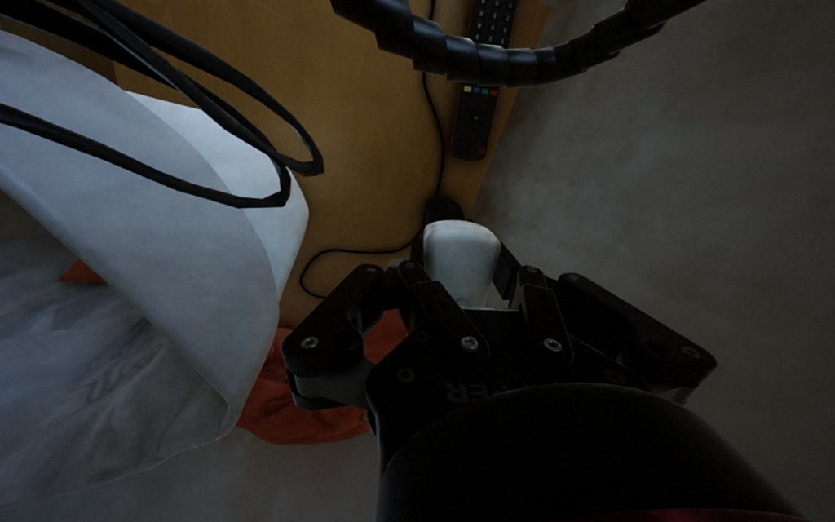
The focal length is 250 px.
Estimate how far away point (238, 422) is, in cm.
41.3
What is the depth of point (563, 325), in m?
0.086
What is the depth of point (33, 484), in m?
0.159
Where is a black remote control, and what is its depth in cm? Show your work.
Pixel: (466, 121)
Opposite edges: (455, 117), (491, 125)
Size in pixels = √((491 - 455)² + (125 - 117)²) = 37 px
Physical size ≈ 4.9 cm
Distance = focal length · physical size / size in pixels = 250 · 4.9 / 37 = 33.1 cm
